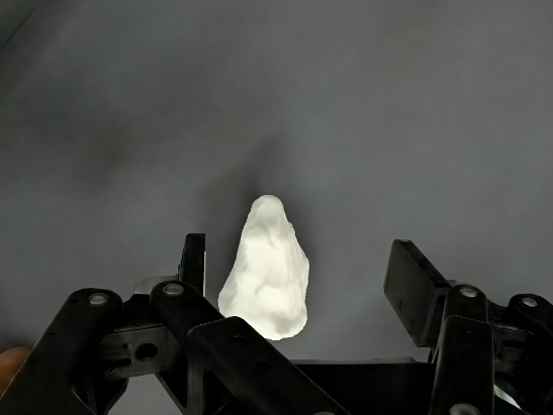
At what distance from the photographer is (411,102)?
0.709 ft

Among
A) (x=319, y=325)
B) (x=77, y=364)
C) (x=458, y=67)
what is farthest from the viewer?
(x=319, y=325)

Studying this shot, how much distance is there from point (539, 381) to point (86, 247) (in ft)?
0.659

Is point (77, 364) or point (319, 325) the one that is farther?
point (319, 325)

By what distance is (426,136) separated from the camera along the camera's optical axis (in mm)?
223

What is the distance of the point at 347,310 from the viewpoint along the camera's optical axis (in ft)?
0.822

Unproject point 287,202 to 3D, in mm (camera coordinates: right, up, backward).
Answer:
(5, 2, -225)

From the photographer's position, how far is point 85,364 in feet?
0.287

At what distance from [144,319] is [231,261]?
0.122m

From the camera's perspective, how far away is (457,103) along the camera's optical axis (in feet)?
0.718

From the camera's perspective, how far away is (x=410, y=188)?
0.231 m

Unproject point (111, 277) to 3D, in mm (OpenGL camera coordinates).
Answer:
(-82, -35, -227)

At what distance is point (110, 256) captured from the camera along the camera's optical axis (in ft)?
0.734

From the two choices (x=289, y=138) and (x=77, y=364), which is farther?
(x=289, y=138)

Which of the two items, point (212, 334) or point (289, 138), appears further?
point (289, 138)

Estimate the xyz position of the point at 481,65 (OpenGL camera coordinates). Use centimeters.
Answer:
(10.1, 7.0, -21.4)

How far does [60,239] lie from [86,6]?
11.2 centimetres

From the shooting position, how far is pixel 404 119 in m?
0.218

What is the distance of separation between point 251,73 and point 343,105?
0.044 m

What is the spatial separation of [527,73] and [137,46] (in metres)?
0.191

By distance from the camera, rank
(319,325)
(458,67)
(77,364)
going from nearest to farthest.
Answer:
(77,364), (458,67), (319,325)

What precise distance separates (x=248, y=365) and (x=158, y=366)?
0.040 m

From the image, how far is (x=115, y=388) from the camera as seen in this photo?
0.357 ft
